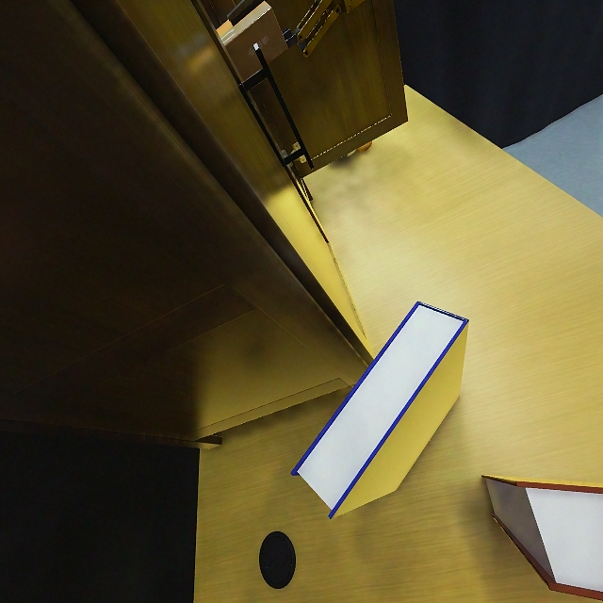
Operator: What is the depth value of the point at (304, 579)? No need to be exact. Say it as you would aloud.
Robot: Fourteen inches.
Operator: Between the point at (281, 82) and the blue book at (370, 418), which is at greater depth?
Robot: The point at (281, 82).
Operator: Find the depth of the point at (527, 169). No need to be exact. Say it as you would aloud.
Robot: Twenty inches.
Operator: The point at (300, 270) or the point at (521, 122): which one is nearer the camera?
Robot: The point at (300, 270).
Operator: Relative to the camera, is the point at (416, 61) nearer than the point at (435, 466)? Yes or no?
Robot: No.
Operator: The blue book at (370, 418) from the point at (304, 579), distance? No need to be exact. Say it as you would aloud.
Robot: Thirteen inches.
